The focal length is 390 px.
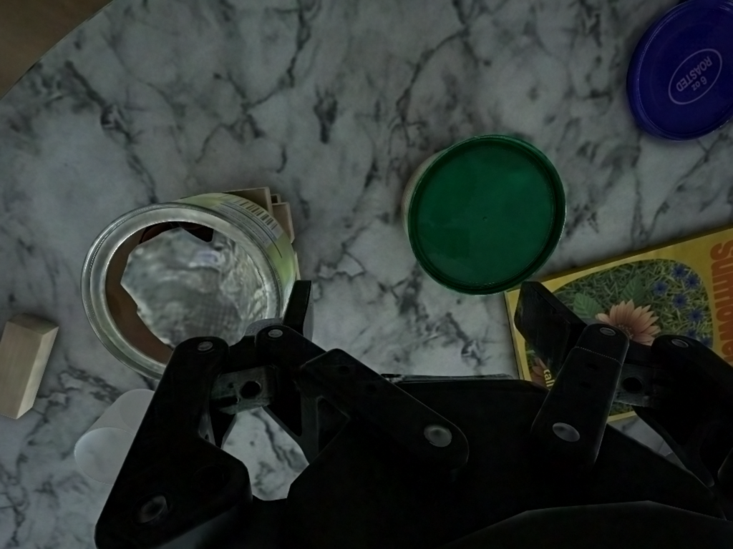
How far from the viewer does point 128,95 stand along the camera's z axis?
242 mm

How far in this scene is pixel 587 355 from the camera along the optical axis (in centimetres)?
9.9

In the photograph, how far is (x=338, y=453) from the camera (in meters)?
0.077

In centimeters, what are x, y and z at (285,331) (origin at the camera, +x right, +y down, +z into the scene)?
(-2.4, 1.7, 11.3)

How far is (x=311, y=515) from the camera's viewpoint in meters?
0.065

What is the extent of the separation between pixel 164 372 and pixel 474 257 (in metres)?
0.168

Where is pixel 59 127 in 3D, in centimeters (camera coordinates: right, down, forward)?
(-19.4, -9.3, 24.4)

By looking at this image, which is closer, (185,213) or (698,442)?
(698,442)

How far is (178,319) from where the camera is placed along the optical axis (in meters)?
0.183

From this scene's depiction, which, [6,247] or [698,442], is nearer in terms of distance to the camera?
[698,442]

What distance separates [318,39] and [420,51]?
6.5 centimetres

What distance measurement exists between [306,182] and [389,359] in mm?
149

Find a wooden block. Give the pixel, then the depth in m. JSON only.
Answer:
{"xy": [25, 359], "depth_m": 0.269}

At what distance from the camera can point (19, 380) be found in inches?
10.73

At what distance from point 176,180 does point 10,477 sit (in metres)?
0.284

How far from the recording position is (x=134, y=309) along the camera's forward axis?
0.200 metres

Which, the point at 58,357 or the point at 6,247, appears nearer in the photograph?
the point at 6,247

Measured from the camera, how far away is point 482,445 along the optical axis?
0.080 metres
